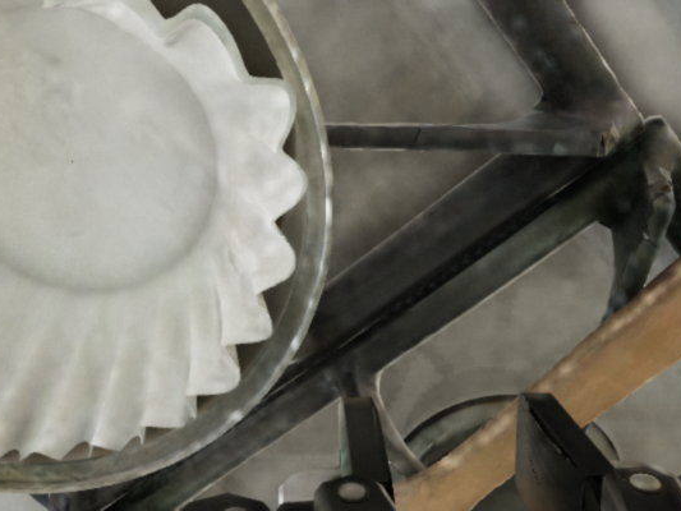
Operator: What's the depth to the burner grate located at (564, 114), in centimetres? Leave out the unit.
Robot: 23.8
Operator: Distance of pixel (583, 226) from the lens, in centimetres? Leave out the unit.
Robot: 25.3
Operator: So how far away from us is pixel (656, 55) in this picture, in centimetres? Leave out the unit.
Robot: 24.2
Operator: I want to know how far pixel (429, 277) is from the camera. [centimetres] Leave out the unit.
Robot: 26.2
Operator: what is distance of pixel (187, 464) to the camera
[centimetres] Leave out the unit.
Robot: 29.9
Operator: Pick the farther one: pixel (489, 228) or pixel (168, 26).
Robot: pixel (489, 228)
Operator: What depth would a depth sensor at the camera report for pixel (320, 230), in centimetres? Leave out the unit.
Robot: 17.6
